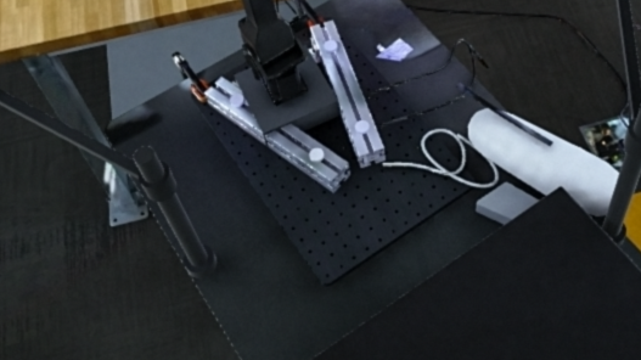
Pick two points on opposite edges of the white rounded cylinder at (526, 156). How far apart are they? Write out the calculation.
True span ≈ 8.8 cm
Endpoints: (516, 176), (542, 129)
Span in pixels = √((542 − 516)² + (176 − 129)²) = 54 px
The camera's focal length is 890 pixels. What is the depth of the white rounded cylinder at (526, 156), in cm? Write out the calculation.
Depth = focal length × true span / span in pixels = 890 × 8.8 / 54 = 145.0 cm
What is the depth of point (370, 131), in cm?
150.3
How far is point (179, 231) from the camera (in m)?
1.299
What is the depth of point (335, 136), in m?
1.549
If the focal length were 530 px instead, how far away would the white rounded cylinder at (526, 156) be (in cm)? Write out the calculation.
Depth = focal length × true span / span in pixels = 530 × 8.8 / 54 = 86.4 cm
